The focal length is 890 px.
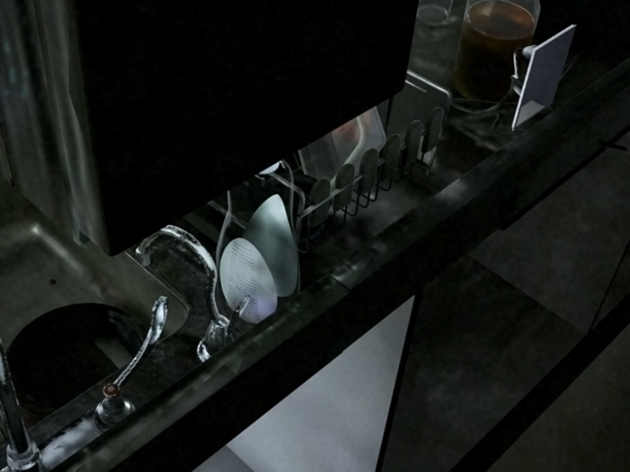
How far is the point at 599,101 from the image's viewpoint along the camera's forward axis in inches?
48.69

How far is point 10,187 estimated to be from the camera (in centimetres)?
125.6

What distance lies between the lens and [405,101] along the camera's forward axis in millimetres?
1385

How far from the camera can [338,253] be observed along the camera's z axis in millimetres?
1109

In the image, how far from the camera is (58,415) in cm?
93.4

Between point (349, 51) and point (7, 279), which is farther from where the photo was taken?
point (7, 279)

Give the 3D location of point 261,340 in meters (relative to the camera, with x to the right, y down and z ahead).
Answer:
(-0.054, 0.105, 0.893)

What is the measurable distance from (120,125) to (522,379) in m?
1.556

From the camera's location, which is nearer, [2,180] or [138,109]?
[138,109]

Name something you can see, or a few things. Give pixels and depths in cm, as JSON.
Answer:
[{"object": "small faucet", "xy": [218, 330], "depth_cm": 96.7}, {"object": "tap handle", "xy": [161, 302], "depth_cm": 91.2}]

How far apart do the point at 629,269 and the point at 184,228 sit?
1.449 metres

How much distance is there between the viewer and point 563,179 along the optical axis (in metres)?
1.277

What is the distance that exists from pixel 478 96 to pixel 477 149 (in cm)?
11.5

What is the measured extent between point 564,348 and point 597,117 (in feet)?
2.988

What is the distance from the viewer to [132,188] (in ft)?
2.007

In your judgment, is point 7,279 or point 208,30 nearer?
point 208,30

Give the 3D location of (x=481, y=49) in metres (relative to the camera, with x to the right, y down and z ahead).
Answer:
(0.248, -0.278, 1.328)

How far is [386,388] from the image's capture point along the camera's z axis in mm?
1261
